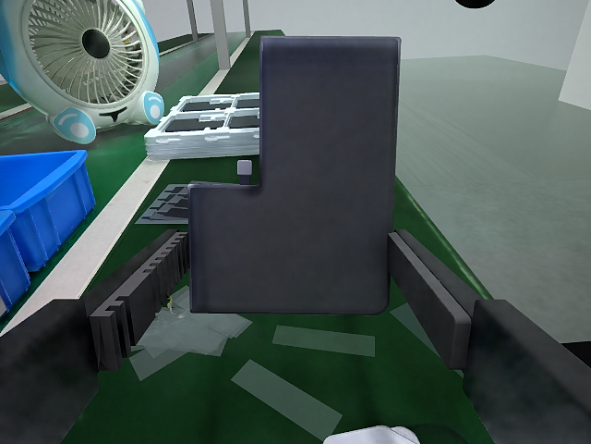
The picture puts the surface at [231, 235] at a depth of 11.9 centimeters.
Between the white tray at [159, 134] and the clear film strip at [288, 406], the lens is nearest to the clear film strip.
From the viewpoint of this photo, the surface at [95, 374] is 7.0 centimeters away.
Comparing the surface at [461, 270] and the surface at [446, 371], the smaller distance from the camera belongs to the surface at [446, 371].
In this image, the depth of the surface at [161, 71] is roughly 141.8 centimeters.
